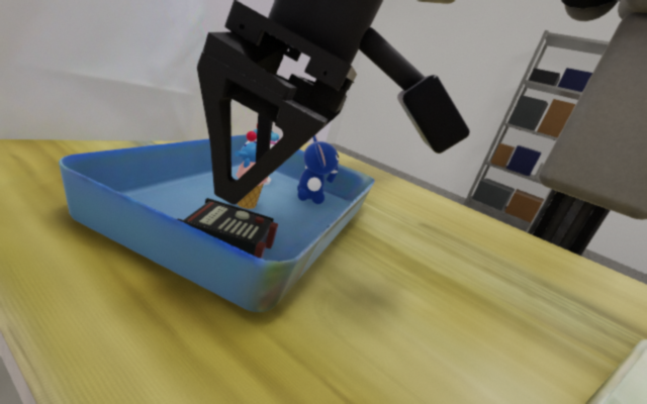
The camera sees pixel (85, 164) at a depth of 0.25 metres.
From where the picture was taken, pixel (269, 57) is about 0.19 metres away.
Pixel (246, 148) appears at a camera distance of 0.31 metres.
Seen from the camera, pixel (220, 142) lies at a depth of 0.18 metres.
The straight-line distance between pixel (269, 57) and pixel (220, 142) is 0.06 metres.
From where the picture was taken, pixel (142, 198) is about 0.29 metres away.
